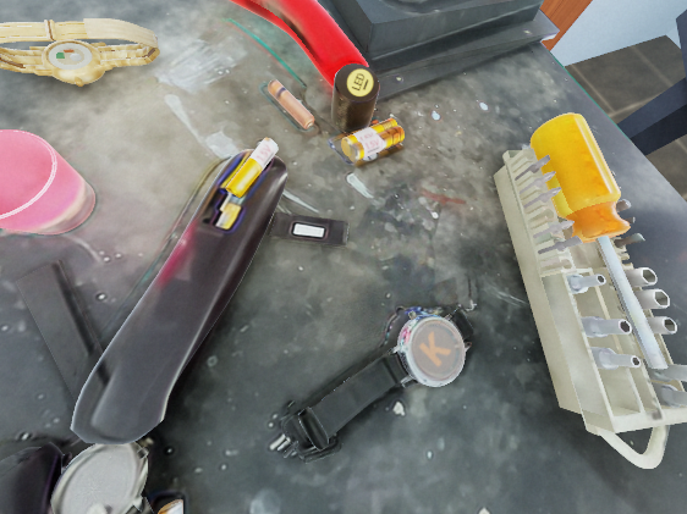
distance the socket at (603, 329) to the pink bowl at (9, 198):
14.4 inches
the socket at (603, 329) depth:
5.1 inches
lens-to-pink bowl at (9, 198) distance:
5.7 inches
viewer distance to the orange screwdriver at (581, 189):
5.9 inches
